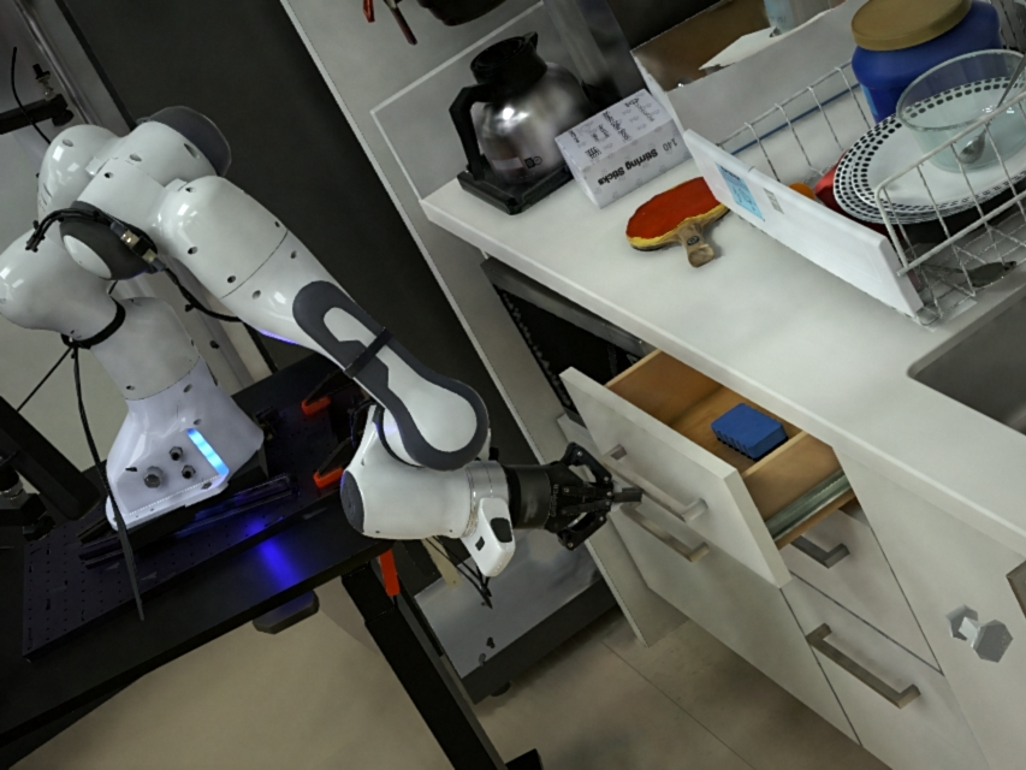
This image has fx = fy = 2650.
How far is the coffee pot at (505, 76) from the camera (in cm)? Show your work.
Physical span ≈ 18.8 cm
Opposite edges: (460, 140), (578, 81)
Span in pixels = √((578 − 460)² + (140 − 81)²) = 132 px
Depth = focal length × physical span / span in pixels = 2650 × 18.8 / 132 = 377.4 cm
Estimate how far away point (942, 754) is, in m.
3.287
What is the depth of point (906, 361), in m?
2.832
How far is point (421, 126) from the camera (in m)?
3.841
